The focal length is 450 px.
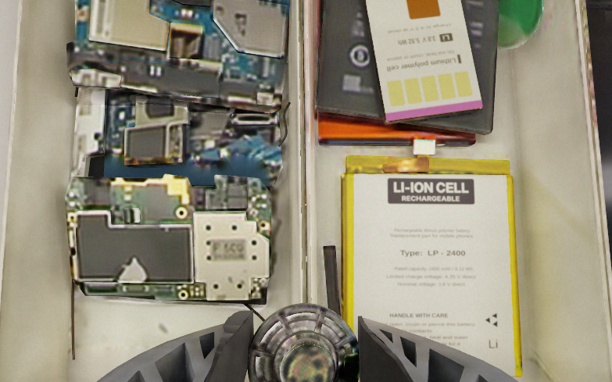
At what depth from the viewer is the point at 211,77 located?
15.7 cm

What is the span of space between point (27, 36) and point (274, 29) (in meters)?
0.080

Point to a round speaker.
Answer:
(313, 362)

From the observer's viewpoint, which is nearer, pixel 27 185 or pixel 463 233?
pixel 27 185

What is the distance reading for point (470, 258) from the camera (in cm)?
16.7

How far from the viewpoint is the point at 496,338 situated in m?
0.164

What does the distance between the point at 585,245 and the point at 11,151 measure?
17.7cm

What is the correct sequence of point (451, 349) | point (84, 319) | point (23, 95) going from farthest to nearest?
point (84, 319) → point (23, 95) → point (451, 349)

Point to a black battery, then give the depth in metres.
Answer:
(339, 40), 0.167 metres

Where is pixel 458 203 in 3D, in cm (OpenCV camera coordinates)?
(5.7, 0.5, 17.0)

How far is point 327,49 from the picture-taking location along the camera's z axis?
6.53 inches

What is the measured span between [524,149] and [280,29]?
4.02 inches

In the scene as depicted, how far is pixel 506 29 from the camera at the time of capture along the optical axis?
6.81 inches

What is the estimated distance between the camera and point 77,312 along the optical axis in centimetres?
16.5

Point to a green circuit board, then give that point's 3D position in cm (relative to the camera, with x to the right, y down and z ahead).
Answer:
(148, 218), at (-5.3, 0.9, 15.2)

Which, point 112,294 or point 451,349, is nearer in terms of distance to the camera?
point 451,349

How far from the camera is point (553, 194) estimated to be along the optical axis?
6.14 inches

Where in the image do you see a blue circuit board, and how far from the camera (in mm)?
(171, 13), 157 mm

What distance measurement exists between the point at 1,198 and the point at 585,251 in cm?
20.5

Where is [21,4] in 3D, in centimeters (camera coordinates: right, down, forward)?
(-8.9, -5.8, 14.0)

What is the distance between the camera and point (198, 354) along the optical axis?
0.087 m
